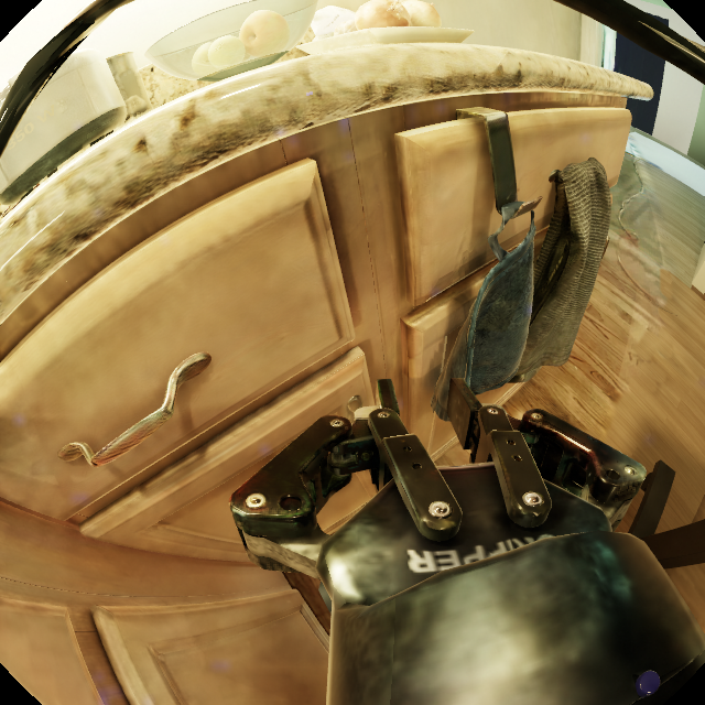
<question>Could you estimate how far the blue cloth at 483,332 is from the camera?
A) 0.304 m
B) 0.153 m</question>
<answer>A</answer>
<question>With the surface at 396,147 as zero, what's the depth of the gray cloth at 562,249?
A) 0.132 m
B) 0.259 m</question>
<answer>A</answer>
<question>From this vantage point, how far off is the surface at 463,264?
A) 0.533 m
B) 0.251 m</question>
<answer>B</answer>
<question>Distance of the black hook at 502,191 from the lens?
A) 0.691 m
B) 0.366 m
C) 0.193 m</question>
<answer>C</answer>
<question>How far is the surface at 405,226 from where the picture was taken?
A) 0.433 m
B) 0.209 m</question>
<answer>B</answer>
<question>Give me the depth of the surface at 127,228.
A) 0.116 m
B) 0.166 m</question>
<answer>A</answer>
